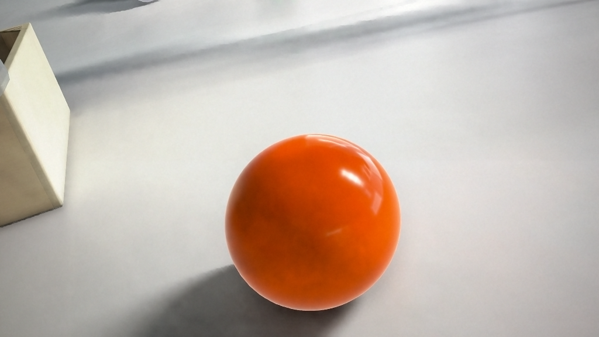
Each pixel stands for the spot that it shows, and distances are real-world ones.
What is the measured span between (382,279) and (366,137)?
0.313 ft

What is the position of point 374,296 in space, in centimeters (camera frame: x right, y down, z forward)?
(2.3, 3.9, 16.6)

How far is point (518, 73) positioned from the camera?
0.280 meters

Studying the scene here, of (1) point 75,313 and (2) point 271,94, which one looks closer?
(1) point 75,313

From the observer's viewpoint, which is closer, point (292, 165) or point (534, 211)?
point (292, 165)

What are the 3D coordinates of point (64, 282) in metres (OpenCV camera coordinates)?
(-0.087, 0.042, 0.204)

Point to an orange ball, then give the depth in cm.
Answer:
(312, 196), 13.9 cm

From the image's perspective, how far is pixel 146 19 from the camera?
1.843 feet

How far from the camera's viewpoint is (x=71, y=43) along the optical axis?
0.536 meters

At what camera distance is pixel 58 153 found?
28.2 cm

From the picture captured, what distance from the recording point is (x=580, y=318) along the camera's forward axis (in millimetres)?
145

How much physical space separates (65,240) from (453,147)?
16.7cm

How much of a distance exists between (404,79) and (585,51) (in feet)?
0.308

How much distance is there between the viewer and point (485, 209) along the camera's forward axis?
191mm

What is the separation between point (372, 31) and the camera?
384 millimetres

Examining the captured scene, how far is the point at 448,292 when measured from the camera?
6.37 inches

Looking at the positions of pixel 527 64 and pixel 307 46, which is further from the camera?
pixel 307 46

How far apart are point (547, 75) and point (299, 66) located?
148 mm
